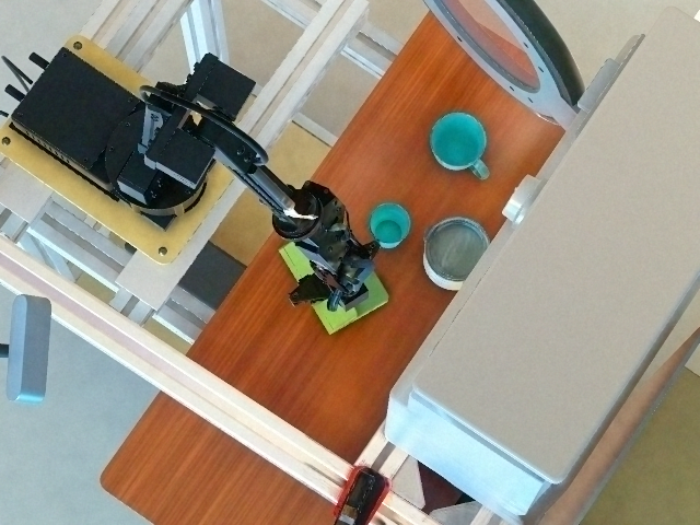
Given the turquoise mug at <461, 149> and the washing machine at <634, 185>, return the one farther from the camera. The turquoise mug
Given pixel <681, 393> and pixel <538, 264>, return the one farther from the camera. Pixel <681, 393>
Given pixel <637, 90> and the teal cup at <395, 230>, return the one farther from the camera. The teal cup at <395, 230>
